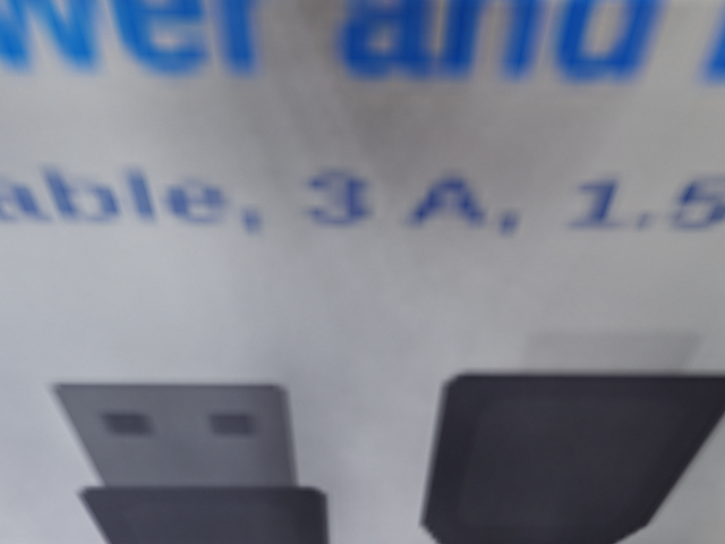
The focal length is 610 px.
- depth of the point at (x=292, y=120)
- It's 25 millimetres away.
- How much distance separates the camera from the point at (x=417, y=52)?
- The depth is 23 millimetres.
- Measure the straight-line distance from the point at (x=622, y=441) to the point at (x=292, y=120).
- It's about 31 millimetres.
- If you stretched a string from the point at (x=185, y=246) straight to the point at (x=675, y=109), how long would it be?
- 22 millimetres
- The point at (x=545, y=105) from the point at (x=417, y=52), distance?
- About 6 millimetres.
